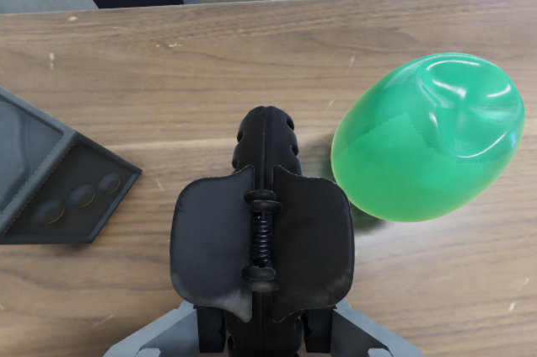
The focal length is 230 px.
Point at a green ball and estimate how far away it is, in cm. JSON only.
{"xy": [440, 139], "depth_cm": 7.1}
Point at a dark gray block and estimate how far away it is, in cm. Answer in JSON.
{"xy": [4, 141], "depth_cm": 9.2}
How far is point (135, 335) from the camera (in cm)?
6.4
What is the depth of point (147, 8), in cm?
16.7
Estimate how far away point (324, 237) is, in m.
0.06
